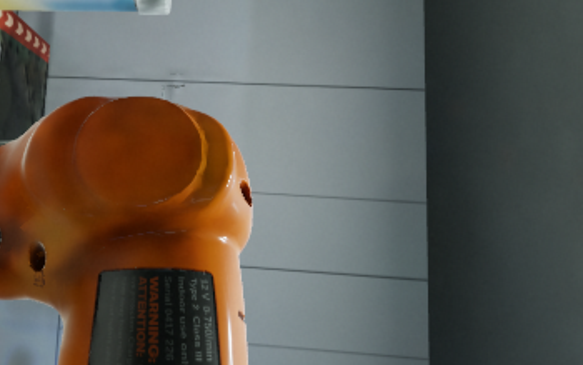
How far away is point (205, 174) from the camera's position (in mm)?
103

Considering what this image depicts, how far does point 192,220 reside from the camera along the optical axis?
0.339 feet

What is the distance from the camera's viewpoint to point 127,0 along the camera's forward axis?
0.998ft

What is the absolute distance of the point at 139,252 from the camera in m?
0.097

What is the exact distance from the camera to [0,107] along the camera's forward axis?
100.3 cm

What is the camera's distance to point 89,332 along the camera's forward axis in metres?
0.090

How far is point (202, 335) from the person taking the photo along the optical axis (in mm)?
96

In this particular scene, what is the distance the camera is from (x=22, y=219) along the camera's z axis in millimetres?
94

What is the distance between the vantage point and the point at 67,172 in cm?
9.2
